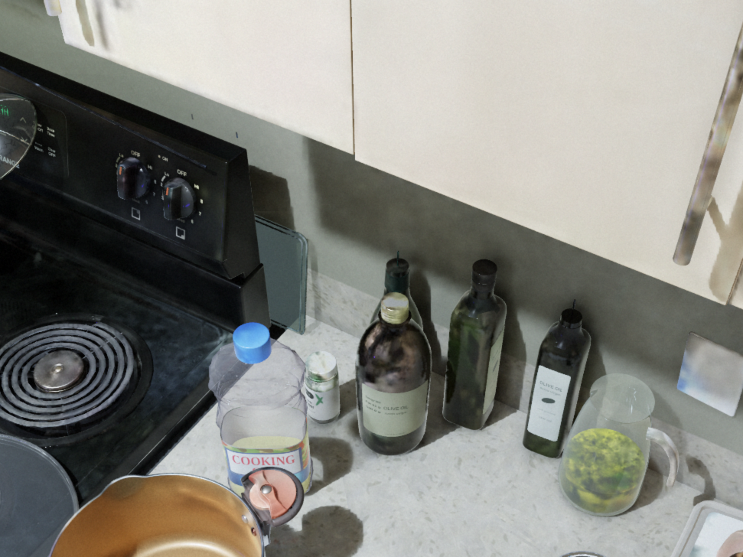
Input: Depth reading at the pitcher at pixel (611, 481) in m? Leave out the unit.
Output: 1.21
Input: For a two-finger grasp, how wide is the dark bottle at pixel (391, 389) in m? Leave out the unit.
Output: 0.10
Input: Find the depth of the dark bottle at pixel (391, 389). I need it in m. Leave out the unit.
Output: 1.21
